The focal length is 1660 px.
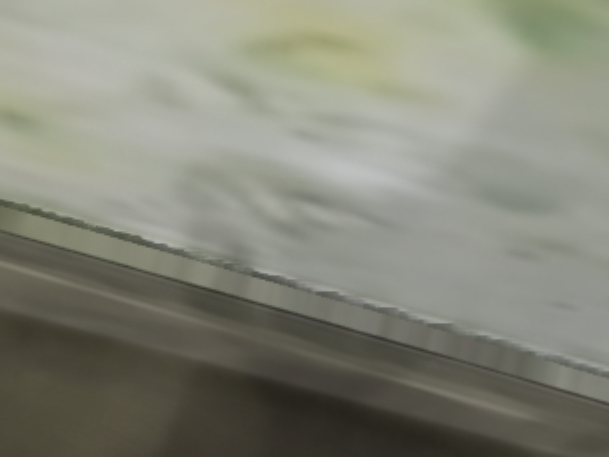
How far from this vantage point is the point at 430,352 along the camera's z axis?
8.10 inches

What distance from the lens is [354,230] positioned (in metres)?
0.18

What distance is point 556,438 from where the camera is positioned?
237mm

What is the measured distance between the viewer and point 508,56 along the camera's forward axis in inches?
4.94

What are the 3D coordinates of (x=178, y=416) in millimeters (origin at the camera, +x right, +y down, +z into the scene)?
(-19, 29, 254)

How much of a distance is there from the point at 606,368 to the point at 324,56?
0.09 meters

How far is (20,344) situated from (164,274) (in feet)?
0.20

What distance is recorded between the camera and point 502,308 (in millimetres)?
194

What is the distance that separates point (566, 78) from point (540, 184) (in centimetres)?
2.5

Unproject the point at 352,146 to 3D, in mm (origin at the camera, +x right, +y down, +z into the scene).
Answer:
(4, -7, 153)

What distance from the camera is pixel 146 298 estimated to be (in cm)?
21.7

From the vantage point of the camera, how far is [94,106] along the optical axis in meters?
0.16

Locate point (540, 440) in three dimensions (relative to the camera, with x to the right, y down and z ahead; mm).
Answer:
(34, 30, 242)

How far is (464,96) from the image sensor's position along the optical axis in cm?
13.5

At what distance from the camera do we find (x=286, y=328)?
21.3cm
